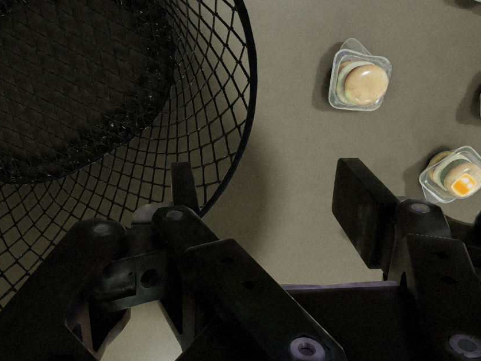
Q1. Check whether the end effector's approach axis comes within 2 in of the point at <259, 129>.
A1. Yes.

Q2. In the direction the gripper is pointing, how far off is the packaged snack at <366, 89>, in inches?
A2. 4.3 in.

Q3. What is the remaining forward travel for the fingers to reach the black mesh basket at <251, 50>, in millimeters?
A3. 26 mm.

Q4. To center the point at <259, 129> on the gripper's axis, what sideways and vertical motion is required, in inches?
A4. 1.1 in to the right, 1.0 in down.

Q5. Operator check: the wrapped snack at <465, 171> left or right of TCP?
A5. Right.

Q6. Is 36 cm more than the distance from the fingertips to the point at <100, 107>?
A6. Yes.

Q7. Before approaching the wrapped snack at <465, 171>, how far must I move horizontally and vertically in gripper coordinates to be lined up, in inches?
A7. 6.0 in to the right, 1.8 in down.

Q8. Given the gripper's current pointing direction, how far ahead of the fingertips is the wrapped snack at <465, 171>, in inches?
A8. 4.5 in.

